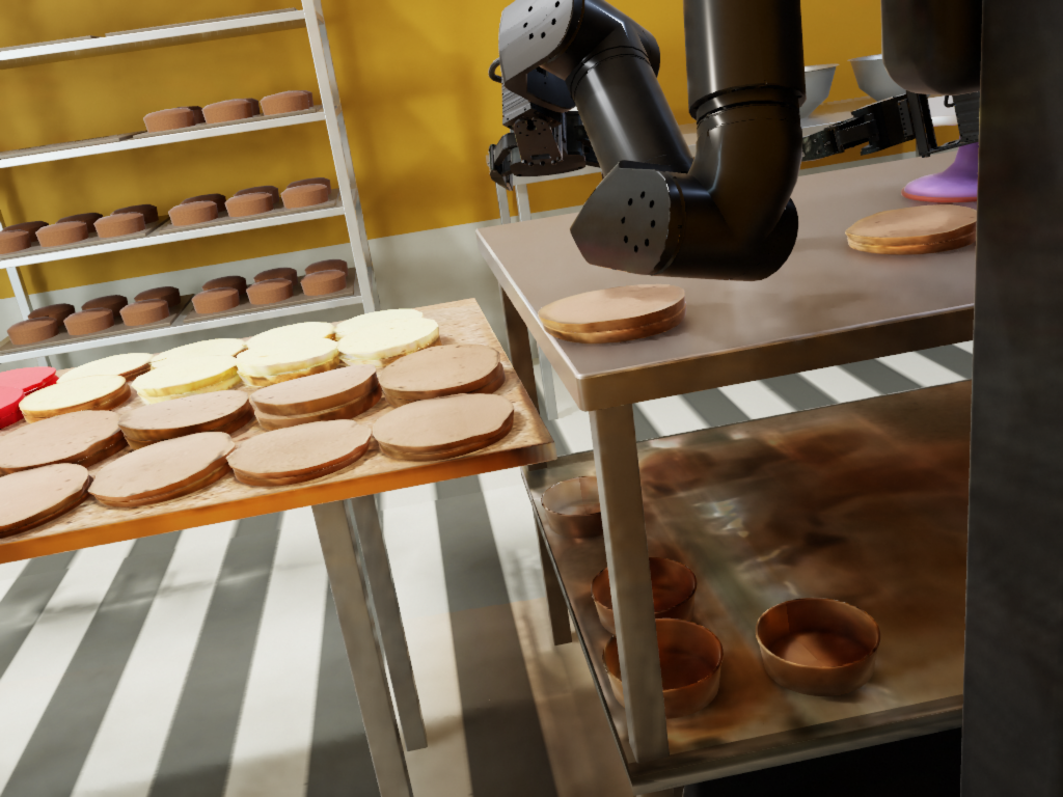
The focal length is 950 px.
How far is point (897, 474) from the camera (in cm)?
168.9
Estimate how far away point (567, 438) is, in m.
3.134
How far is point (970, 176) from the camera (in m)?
1.466
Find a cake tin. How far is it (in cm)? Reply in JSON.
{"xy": [828, 658], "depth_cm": 123.4}
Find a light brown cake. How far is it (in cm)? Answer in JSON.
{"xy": [436, 440], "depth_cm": 101.9}
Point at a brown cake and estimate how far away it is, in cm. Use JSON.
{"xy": [618, 309], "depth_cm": 103.9}
